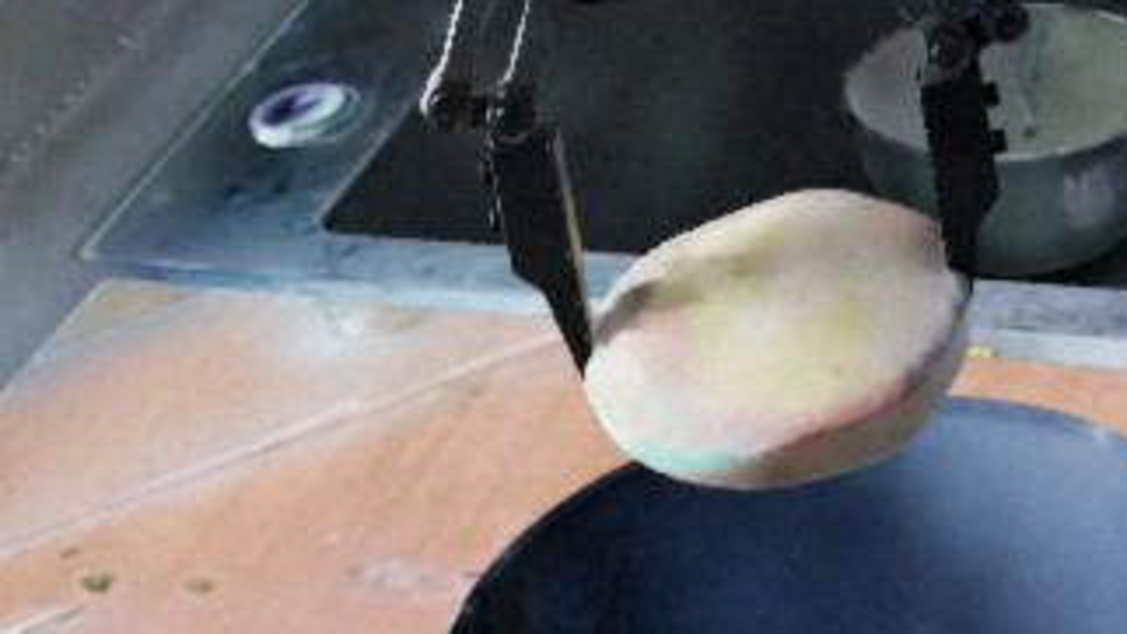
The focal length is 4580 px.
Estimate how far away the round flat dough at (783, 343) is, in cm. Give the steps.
Physical size ≈ 8.1 cm
Edge pixels: (595, 407), (969, 282)
Apparent size = sqrt((969 - 595)^2 + (407 - 282)^2) = 394 px
Distance = focal length * physical size / apparent size = 4580 * 8.1 / 394 = 94.2 cm
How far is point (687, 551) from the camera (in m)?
1.017
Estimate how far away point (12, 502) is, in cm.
118.8
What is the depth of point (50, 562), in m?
1.162
